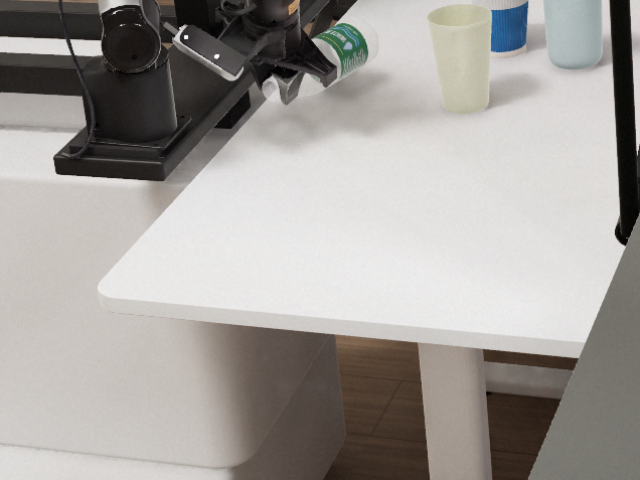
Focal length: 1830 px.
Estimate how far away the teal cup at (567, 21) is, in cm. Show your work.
True size: about 6.9 cm
Opposite edges: (544, 22), (602, 20)
Size in pixels = sqrt((602 - 544)^2 + (22 - 20)^2) = 58 px
Depth = focal length * true size / size in pixels = 1830 * 6.9 / 58 = 217.7 cm
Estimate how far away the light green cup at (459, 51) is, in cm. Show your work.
True size: about 12.7 cm
Opposite edges: (459, 4), (459, 113)
Size in pixels = 113 - 4 = 109 px
Depth = focal length * true size / size in pixels = 1830 * 12.7 / 109 = 213.2 cm
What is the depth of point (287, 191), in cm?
196.6
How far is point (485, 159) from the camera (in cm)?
199.8
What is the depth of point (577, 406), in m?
1.040
